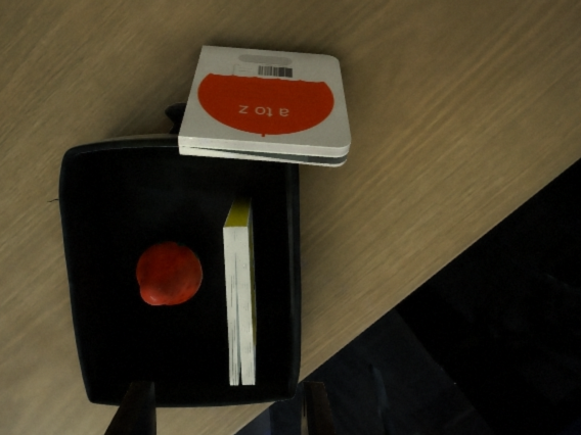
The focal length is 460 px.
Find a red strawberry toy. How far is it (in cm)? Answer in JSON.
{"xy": [170, 282], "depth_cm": 29.1}
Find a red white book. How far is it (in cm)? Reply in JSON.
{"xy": [246, 119], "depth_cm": 25.0}
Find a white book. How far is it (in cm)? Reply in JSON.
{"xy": [243, 244], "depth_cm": 22.6}
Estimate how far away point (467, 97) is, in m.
0.32
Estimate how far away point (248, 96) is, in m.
0.27
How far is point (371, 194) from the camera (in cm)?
33.2
